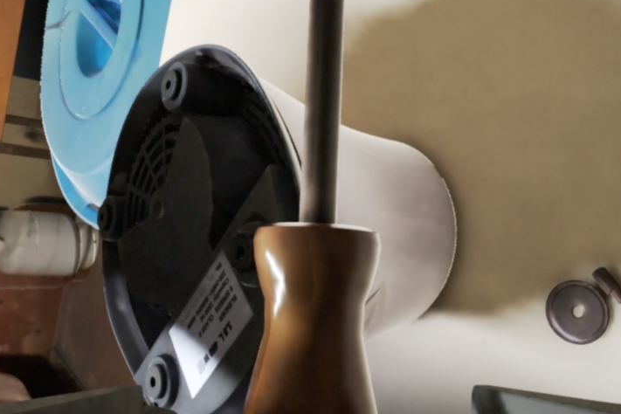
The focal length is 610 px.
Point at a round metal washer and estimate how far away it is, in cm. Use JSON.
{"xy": [577, 333], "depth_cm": 29.2}
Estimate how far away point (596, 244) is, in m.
0.291
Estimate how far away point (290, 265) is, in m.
0.109
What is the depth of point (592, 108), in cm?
29.9
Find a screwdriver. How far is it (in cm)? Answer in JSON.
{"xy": [308, 312], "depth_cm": 10.9}
